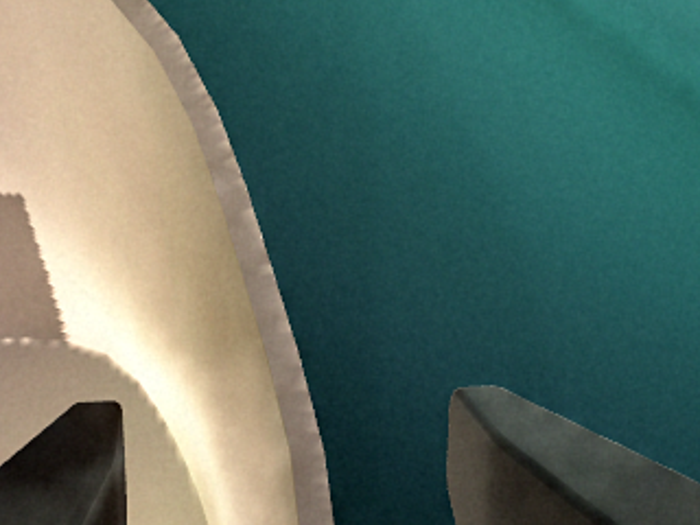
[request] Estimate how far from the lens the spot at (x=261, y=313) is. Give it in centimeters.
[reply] 11.0
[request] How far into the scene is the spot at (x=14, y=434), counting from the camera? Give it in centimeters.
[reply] 24.1
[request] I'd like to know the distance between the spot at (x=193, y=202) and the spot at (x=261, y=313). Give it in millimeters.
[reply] 23
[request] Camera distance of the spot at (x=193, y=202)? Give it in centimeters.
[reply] 12.8
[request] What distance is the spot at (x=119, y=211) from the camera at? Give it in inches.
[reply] 6.5
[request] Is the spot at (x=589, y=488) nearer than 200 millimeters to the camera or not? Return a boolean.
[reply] True
